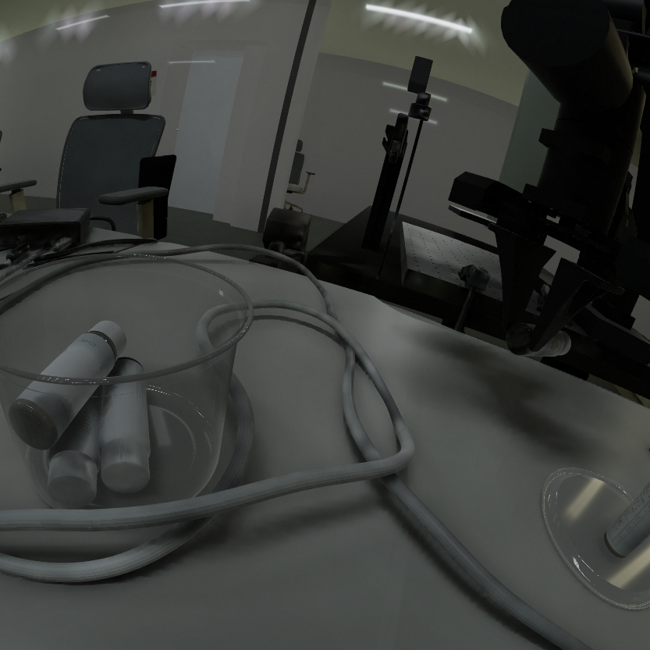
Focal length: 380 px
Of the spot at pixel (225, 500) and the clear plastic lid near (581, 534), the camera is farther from the clear plastic lid near (581, 534).
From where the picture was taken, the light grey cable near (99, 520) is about 9 cm away.
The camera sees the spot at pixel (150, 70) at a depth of 109 cm.
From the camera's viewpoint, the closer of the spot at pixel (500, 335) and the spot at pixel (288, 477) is the spot at pixel (288, 477).
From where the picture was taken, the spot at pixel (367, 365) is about 28 cm away.
